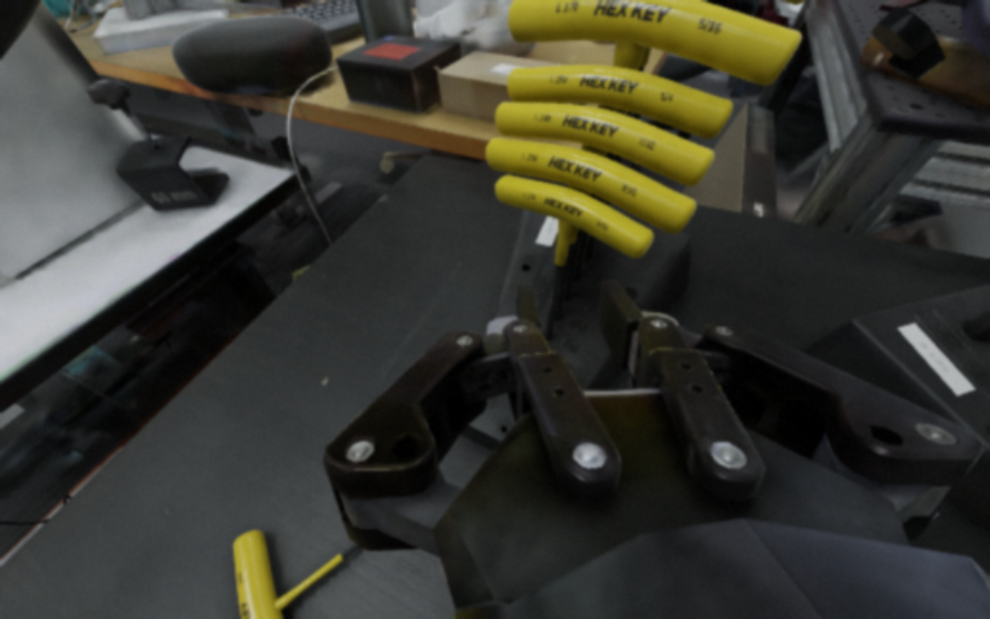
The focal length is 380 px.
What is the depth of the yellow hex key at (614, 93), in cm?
17.3
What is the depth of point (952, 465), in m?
0.07
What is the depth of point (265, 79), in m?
0.51
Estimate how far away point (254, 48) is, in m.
0.48
